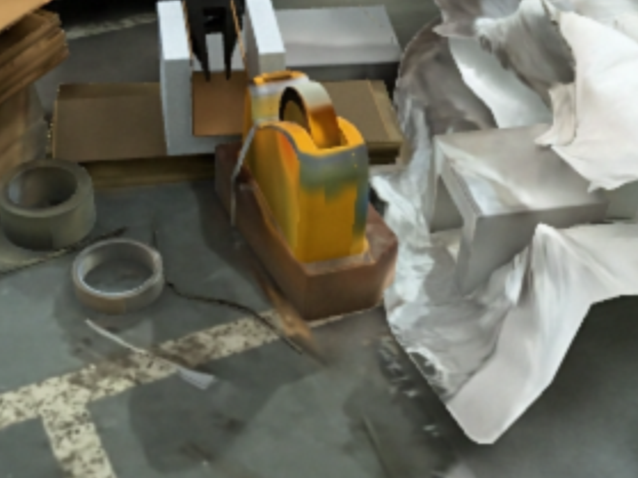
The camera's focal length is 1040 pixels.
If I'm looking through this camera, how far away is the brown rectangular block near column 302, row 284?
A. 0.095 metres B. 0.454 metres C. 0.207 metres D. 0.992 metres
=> D.
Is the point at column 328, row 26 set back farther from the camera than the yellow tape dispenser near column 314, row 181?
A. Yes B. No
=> A.
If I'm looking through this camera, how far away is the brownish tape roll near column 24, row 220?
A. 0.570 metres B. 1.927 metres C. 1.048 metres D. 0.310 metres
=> C.
